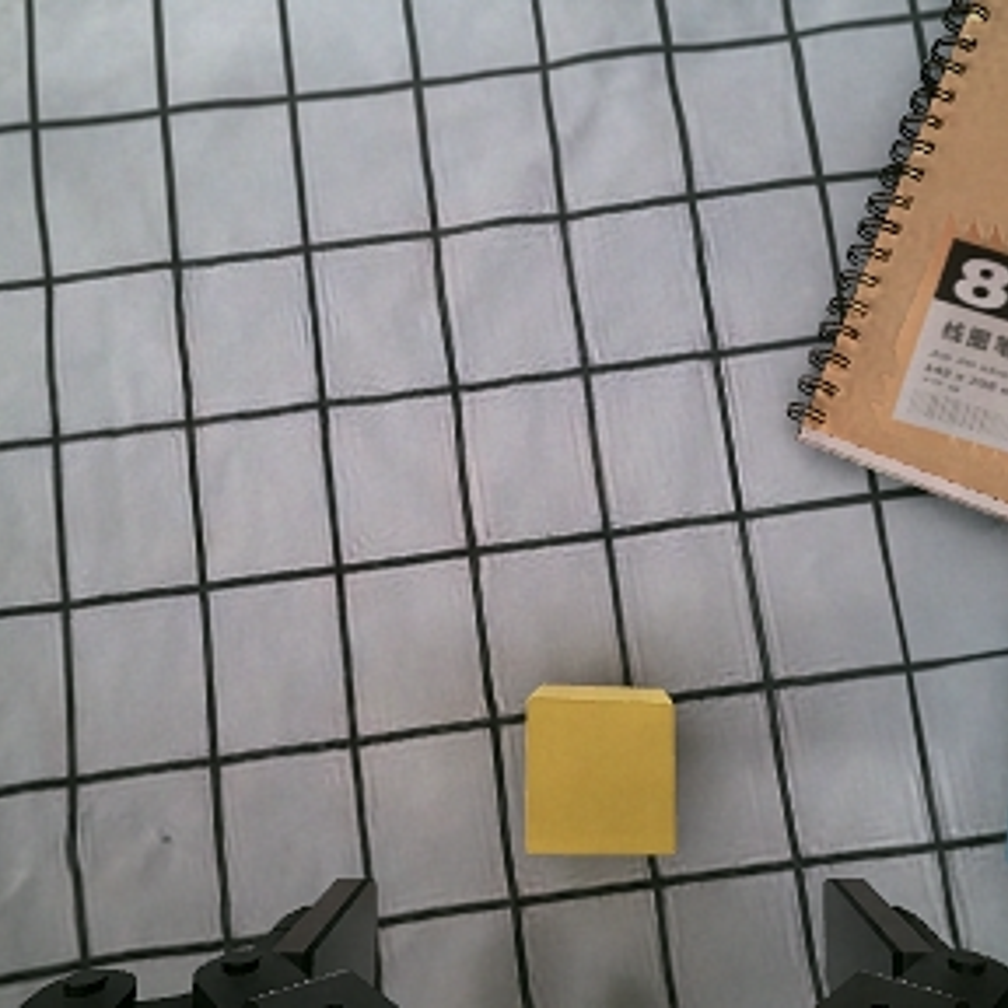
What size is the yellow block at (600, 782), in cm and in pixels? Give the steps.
Actual size ≈ 3.8 cm
Edge pixels: (600, 686), (600, 854)
Apparent size = 854 − 686 = 168 px
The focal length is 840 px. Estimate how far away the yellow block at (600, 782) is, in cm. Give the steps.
Depth = focal length × actual size / apparent size = 840 × 3.8 / 168 = 19.0 cm
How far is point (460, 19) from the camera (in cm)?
25.5
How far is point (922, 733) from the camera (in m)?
0.23
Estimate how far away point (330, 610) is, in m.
0.23
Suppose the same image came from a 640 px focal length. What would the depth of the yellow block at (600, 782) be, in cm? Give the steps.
Depth = focal length × actual size / apparent size = 640 × 3.8 / 168 = 14.5 cm
